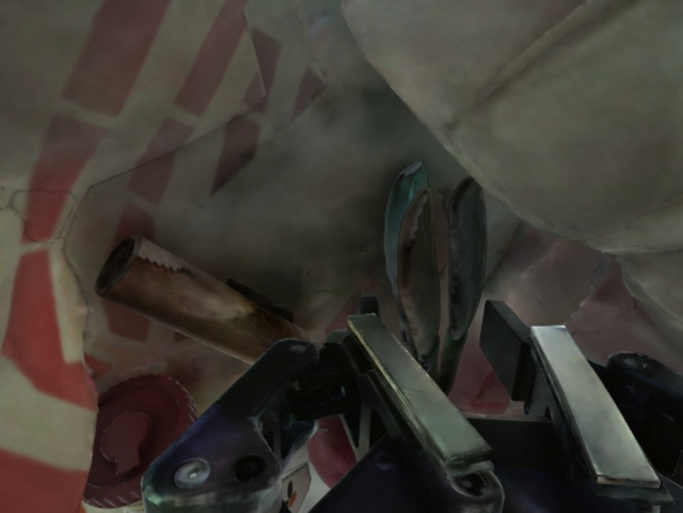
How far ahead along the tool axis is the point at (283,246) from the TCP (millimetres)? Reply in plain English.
That'd be 19 millimeters.
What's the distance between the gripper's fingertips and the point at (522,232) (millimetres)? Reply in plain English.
approx 117 millimeters
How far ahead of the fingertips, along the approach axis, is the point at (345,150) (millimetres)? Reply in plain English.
24 millimeters from the fingertips.
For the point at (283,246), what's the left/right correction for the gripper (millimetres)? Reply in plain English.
Close to 63 millimeters left.
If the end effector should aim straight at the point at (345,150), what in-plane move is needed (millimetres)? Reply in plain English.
About 35 millimeters left and 67 millimeters up.
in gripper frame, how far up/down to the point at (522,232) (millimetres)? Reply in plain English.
Shift 15 millimeters up.
